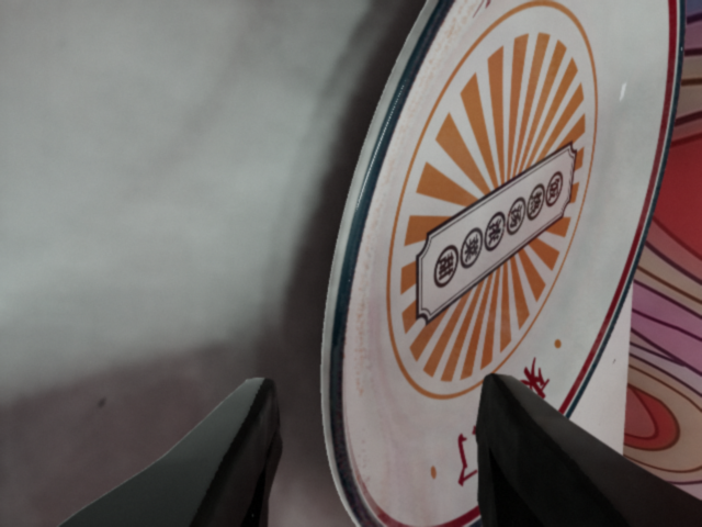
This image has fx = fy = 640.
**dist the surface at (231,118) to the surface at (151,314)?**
Around 1.5 inches.

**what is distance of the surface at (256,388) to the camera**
Around 4.0 inches.

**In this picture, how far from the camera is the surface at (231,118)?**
Around 4.6 inches.

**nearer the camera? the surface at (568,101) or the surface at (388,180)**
The surface at (388,180).

